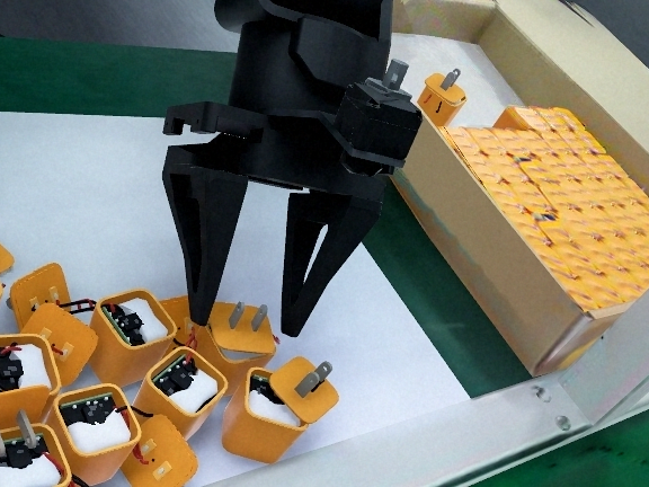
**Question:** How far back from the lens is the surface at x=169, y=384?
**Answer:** 399mm.

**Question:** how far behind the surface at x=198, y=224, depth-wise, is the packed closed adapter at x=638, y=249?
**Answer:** About 233mm.

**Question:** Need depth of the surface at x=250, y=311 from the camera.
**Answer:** About 443mm from the camera.

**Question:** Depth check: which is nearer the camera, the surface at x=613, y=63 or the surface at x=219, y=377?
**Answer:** Going with the surface at x=219, y=377.

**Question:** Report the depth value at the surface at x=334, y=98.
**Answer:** Approximately 414mm.

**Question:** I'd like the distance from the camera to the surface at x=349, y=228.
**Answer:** Depth: 420mm.

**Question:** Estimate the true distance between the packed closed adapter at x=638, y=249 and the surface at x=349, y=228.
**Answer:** That's roughly 332mm.

